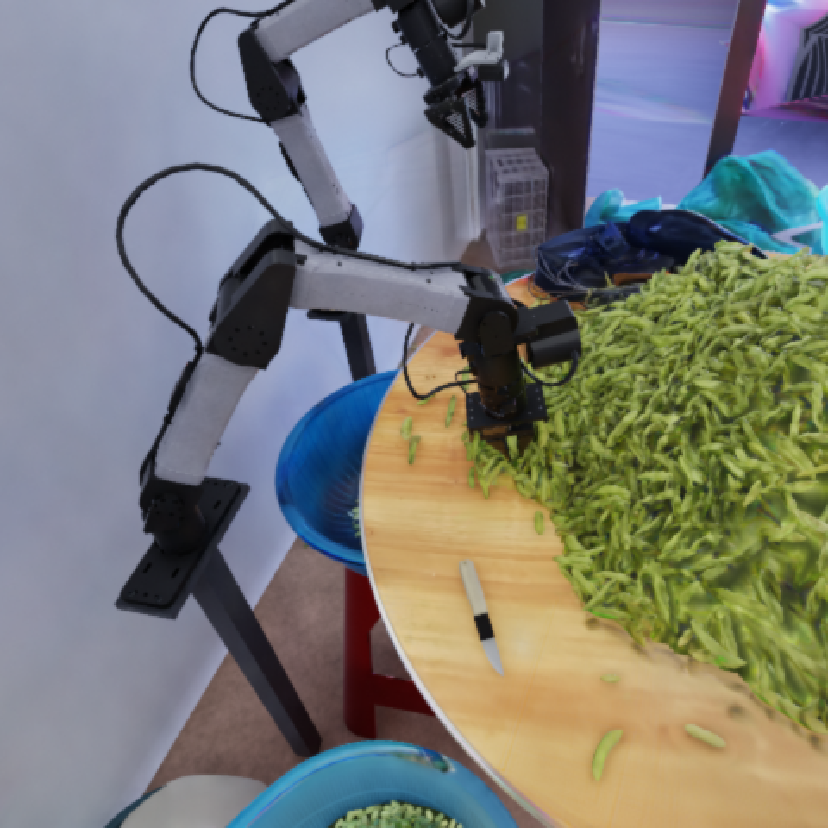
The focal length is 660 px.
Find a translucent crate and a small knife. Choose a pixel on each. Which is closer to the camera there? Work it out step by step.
Translucent crate: pixel (504, 168), depth ~ 253.3 cm
Small knife: pixel (476, 601), depth ~ 80.1 cm
Comparison: 80.1 < 253.3
Closer: small knife
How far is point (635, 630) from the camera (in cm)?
76.0
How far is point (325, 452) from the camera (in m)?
1.162
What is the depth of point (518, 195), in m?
2.537
